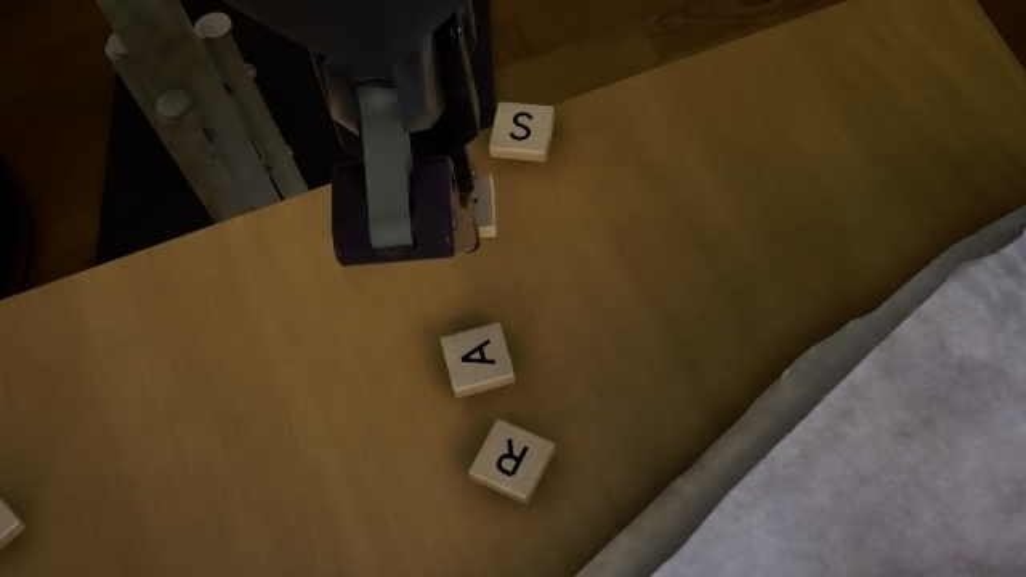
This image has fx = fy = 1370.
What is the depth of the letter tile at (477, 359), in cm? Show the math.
Physical span ≈ 1.9 cm
Opposite edges: (447, 368), (507, 351)
Span in the image = sqrt((507 - 447)^2 + (368 - 351)^2) = 62 px
Distance from the camera = focal length * physical span / span in the image = 1370 * 1.9 / 62 = 42.0 cm
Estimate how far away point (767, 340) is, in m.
0.416
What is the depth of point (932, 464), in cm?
35.3
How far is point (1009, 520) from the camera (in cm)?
34.6
